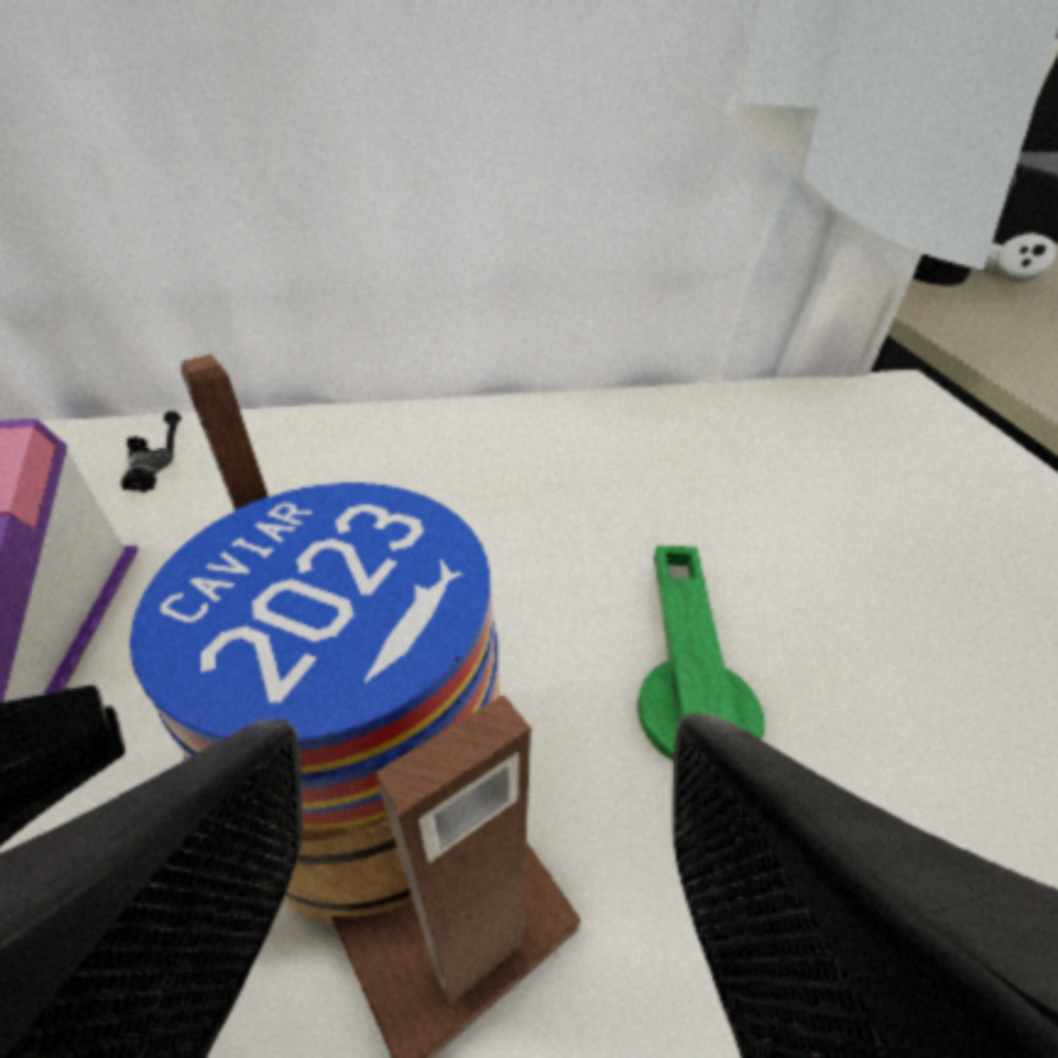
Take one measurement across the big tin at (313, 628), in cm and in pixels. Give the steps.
True size: about 12.1 cm
Endpoints: (142, 686), (489, 570)
Size in pixels = sqrt((489 - 142)^2 + (686 - 570)^2) = 366 px
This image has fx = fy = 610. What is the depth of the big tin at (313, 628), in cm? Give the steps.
Distance from the camera = focal length * true size / size in pixels = 610 * 12.1 / 366 = 20.2 cm
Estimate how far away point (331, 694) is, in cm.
19.0
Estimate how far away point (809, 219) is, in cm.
57.6
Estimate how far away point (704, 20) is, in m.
0.465
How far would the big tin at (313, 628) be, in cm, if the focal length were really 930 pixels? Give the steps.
Distance from the camera = focal length * true size / size in pixels = 930 * 12.1 / 366 = 30.7 cm
